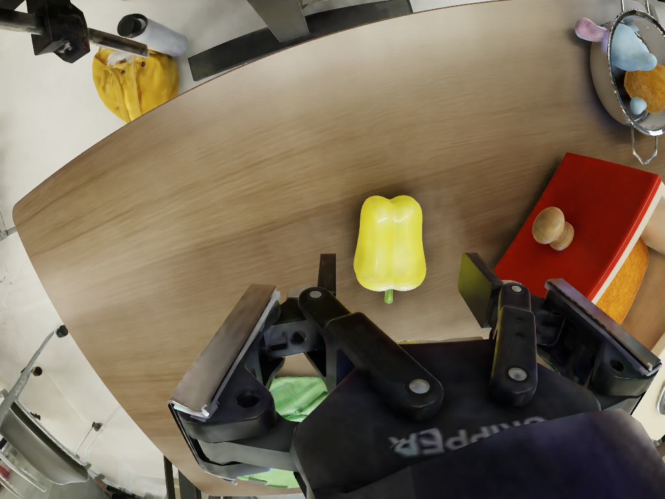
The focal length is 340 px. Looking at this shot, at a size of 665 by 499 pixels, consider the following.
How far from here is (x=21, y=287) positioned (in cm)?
109.9

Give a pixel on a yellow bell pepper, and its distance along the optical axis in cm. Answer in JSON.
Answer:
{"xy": [397, 225], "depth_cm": 19.2}

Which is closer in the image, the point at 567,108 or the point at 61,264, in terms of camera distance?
the point at 567,108

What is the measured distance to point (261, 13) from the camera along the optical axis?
494 millimetres

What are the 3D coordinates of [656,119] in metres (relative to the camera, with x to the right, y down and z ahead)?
(0.267, -0.107, 0.175)

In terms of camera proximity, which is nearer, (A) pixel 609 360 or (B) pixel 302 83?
(A) pixel 609 360

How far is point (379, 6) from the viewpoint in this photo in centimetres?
71.1

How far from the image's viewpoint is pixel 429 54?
188mm

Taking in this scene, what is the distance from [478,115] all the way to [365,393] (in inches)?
7.76

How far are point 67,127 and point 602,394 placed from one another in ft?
4.348

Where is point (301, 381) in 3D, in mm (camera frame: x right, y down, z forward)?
(-27, 114, 279)

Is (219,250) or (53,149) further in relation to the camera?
(53,149)

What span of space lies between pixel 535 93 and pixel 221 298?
28.0 cm

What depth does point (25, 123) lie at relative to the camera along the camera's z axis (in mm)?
836

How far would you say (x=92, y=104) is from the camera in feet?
2.719

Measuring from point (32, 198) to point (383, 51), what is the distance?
320mm

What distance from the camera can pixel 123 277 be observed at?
251 mm

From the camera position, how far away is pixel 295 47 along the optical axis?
0.620 ft
